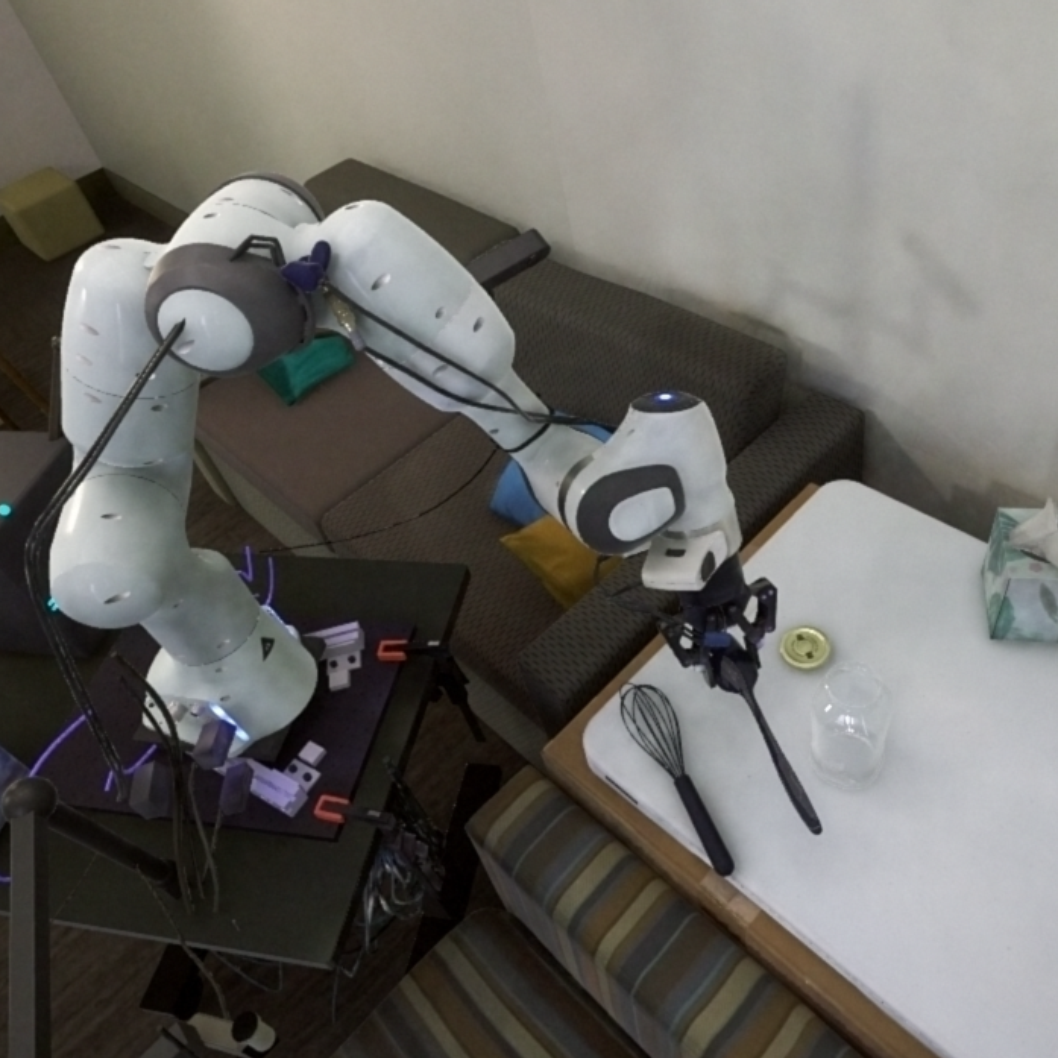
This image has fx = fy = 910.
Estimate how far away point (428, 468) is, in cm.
191.1
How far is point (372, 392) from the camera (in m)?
2.134
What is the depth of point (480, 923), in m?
1.276
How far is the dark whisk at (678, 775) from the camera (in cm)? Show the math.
Actual size ~ 26.1 cm
Edge pixels: (632, 683), (728, 875)
Size in pixels = sqrt((728 - 632)**2 + (875 - 683)**2) = 215 px
Depth = focal length * actual size / size in pixels = 910 * 26.1 / 215 = 110.5 cm
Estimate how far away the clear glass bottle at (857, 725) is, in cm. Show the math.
Actual size ~ 8.0 cm
Edge pixels: (810, 717), (886, 730)
Size in pixels = sqrt((886 - 810)**2 + (730 - 717)**2) = 77 px
Depth = focal length * actual size / size in pixels = 910 * 8.0 / 77 = 94.5 cm
